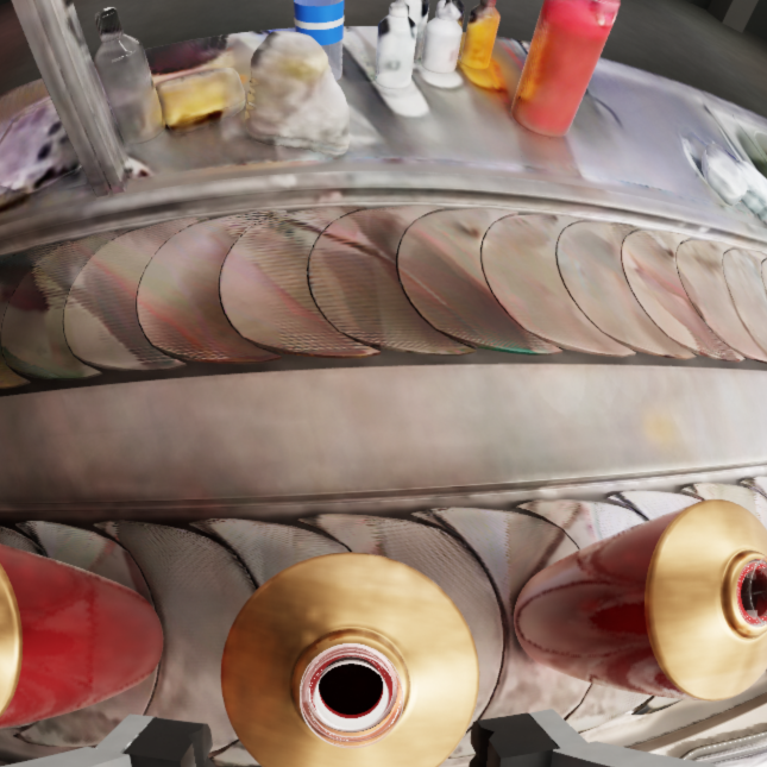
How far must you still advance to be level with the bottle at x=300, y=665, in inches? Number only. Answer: 1.7
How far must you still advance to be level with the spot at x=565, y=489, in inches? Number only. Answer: 10.2
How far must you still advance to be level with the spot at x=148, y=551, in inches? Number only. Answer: 9.4
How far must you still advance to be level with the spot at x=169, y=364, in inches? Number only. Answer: 10.9
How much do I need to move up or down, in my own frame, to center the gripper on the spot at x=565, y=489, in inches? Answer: up: 2.0
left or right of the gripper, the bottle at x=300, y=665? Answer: left
